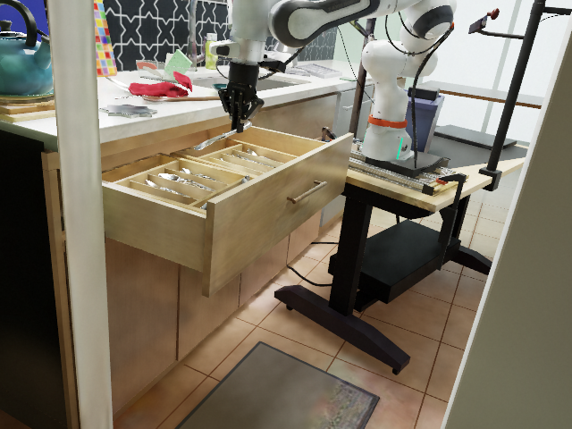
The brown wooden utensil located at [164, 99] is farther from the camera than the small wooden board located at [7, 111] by 0.38 metres.
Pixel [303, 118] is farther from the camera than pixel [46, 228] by 1.04 metres.
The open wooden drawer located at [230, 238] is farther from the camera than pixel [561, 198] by 0.44 metres.
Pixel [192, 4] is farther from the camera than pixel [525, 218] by 1.56 metres.
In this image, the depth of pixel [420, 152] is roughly 1.80 metres.
